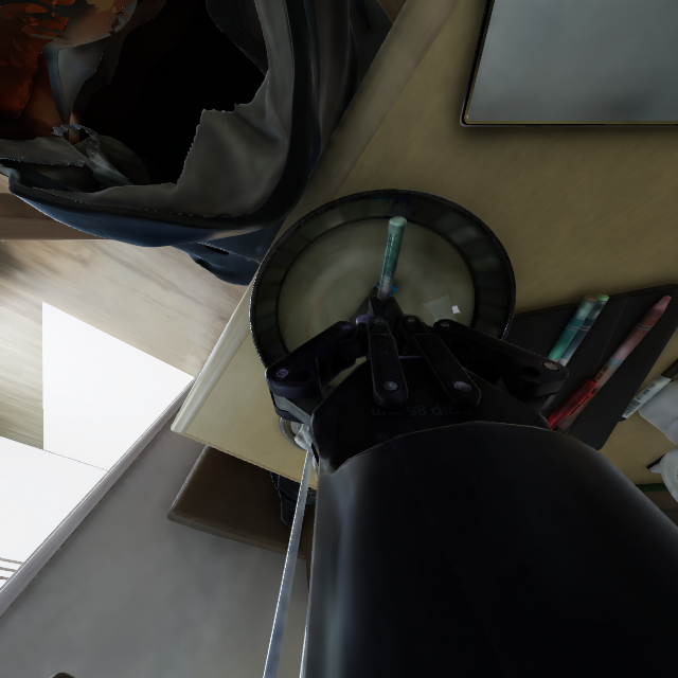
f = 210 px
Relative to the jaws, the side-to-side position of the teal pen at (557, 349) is 18.4 cm to the right.
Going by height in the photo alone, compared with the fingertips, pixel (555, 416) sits lower.
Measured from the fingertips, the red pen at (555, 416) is 27.9 cm away.
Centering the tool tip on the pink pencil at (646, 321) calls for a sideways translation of 24.4 cm to the right.
